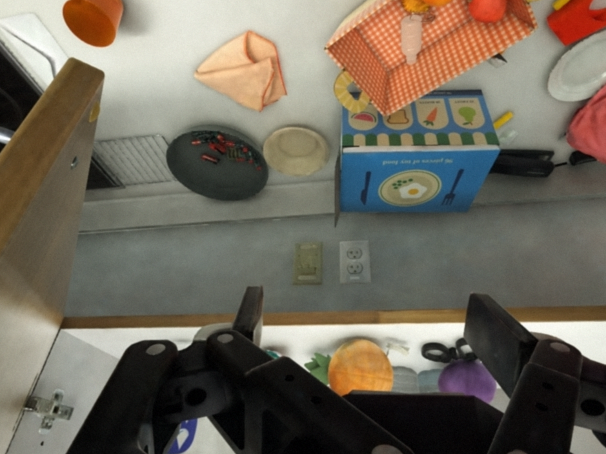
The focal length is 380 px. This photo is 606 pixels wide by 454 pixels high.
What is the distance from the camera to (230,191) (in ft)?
3.45

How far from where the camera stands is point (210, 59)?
72.9cm

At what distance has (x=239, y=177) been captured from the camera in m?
1.01

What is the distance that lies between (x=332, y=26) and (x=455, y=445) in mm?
721

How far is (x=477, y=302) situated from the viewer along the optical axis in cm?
14.8

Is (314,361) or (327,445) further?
(314,361)

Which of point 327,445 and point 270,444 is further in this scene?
point 270,444

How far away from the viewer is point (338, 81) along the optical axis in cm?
64.0

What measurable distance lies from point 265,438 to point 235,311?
31.61 inches

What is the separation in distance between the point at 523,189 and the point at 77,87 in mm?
946

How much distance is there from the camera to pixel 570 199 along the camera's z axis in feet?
2.85

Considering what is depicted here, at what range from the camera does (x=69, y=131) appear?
18.2cm

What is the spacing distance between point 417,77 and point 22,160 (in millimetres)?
660

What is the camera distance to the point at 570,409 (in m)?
0.08

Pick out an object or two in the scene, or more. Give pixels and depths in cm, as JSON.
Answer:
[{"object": "white plate", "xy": [592, 55], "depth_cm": 68.4}]

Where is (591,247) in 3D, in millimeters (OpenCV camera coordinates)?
(610, 43, 795)

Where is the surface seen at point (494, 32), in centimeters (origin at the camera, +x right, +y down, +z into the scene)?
(31.0, -31.5, 60.7)

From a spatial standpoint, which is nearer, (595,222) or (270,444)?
(270,444)
